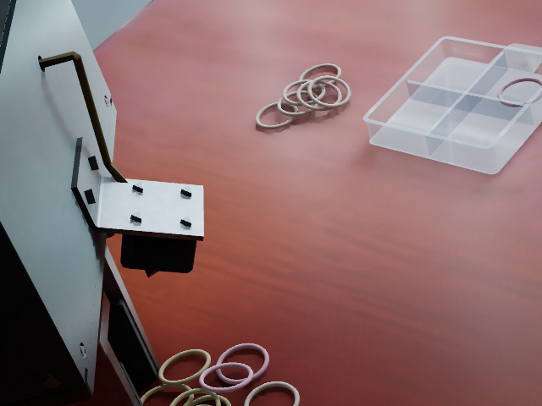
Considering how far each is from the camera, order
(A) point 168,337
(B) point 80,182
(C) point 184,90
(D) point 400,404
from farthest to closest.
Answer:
(C) point 184,90 → (A) point 168,337 → (D) point 400,404 → (B) point 80,182

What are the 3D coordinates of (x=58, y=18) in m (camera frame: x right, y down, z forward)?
(-0.071, -0.062, 0.443)

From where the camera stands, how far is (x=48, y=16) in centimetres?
43.1

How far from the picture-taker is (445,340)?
18.59 inches

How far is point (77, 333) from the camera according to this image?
1.235ft

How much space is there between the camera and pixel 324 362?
48.1cm

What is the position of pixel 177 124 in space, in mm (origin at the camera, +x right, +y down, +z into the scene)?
(-45, -38, 632)

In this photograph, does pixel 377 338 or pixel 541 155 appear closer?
pixel 377 338

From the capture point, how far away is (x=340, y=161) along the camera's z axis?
573 millimetres

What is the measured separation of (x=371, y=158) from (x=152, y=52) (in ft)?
0.571

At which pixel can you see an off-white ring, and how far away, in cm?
(345, 101), 60.2 cm

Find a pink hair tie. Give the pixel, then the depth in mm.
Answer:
(230, 389), 470 mm

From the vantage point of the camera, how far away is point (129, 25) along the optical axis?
2.372ft

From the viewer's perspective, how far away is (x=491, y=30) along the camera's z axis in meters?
0.619

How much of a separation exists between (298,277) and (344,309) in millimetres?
30

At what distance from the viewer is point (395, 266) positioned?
510 mm

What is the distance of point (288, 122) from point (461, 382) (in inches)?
7.42

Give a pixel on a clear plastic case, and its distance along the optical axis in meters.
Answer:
(420, 115), 0.579 meters

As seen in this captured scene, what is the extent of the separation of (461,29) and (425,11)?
0.029m

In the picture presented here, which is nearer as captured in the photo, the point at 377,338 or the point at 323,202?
the point at 377,338
